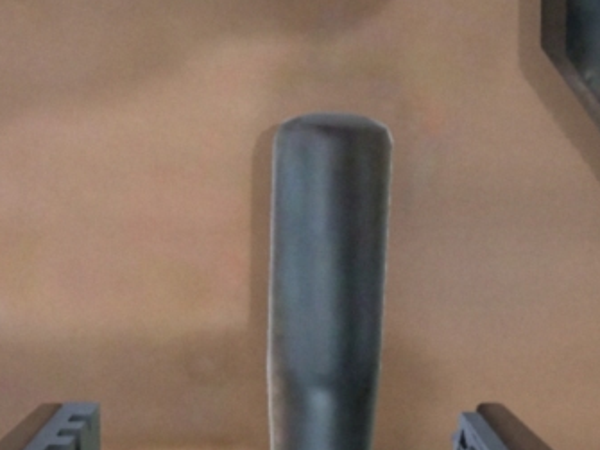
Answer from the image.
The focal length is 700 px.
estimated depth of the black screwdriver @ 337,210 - 0.100 meters
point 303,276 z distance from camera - 0.105 meters
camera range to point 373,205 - 0.102 meters
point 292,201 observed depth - 0.102 meters
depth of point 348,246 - 0.102 meters
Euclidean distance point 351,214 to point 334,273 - 0.009 meters
